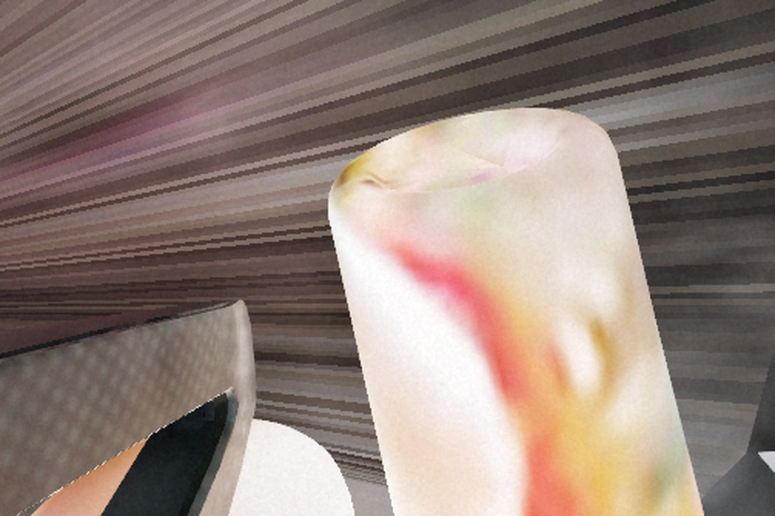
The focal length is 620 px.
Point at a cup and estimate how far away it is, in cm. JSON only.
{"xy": [540, 390], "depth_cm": 6.4}
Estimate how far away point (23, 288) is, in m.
0.09
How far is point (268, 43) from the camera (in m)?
0.08
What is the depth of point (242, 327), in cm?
7.3
